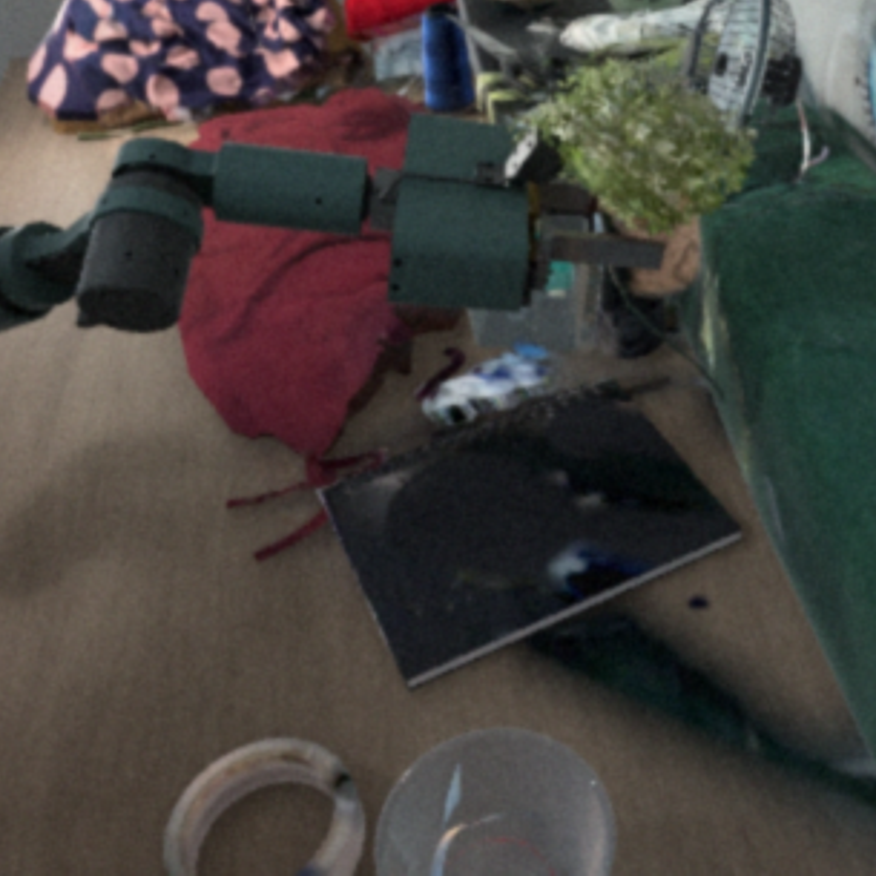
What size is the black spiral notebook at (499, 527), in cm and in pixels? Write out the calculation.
Physical span ≈ 23.4 cm
Opposite edges: (362, 590), (674, 448)
Span in pixels = √((674 − 362)² + (590 − 448)²) = 343 px
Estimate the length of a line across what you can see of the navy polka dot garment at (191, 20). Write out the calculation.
Physical span ≈ 29.6 cm
Opposite edges: (57, 18), (335, 24)
Span in pixels = √((335 − 57)² + (24 − 18)²) = 278 px
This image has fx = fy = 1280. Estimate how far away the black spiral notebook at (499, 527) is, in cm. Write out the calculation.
Distance = focal length × physical span ÷ span in pixels = 1280 × 23.4 ÷ 343 = 87.3 cm
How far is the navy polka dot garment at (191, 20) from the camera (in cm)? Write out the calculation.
Distance = focal length × physical span ÷ span in pixels = 1280 × 29.6 ÷ 278 = 136.3 cm
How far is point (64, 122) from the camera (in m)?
1.421
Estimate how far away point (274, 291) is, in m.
1.059
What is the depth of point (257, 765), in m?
0.706
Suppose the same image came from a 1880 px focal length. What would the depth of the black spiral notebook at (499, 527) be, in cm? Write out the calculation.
Distance = focal length × physical span ÷ span in pixels = 1880 × 23.4 ÷ 343 = 128.3 cm
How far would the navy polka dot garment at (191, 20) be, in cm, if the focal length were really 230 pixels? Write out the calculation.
Distance = focal length × physical span ÷ span in pixels = 230 × 29.6 ÷ 278 = 24.5 cm
